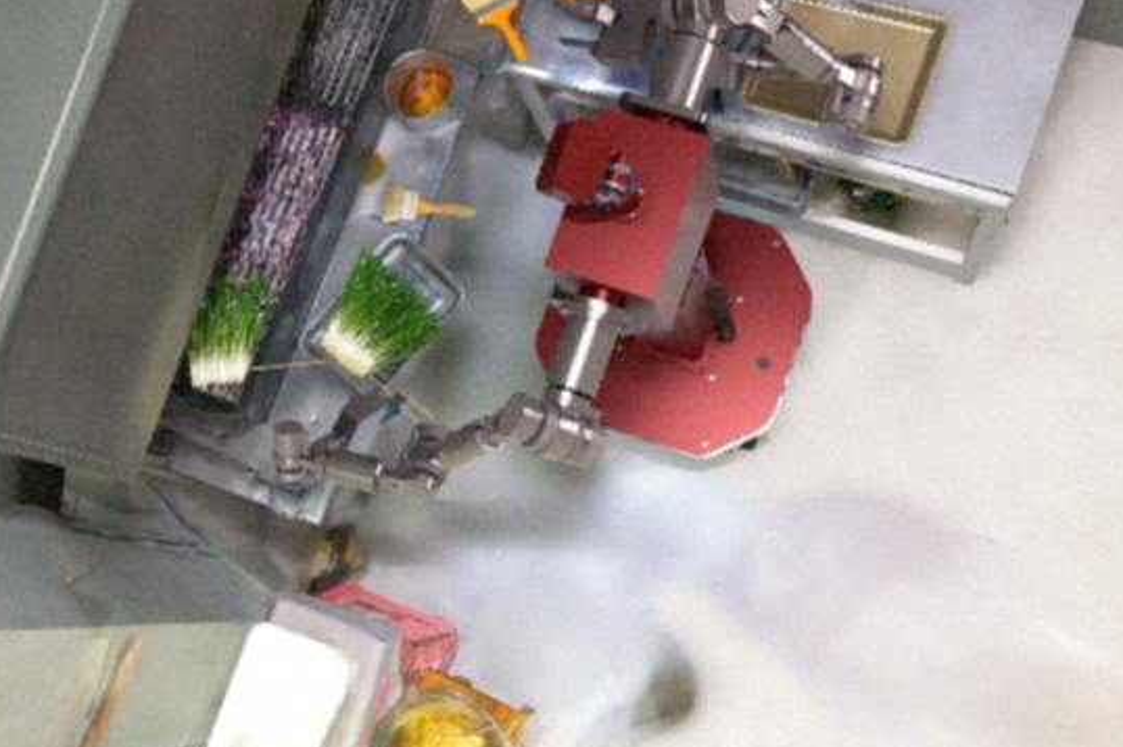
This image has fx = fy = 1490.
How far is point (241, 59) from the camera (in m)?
2.293
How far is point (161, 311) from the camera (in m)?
2.309
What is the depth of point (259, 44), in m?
2.333
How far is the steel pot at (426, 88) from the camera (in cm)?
288.7
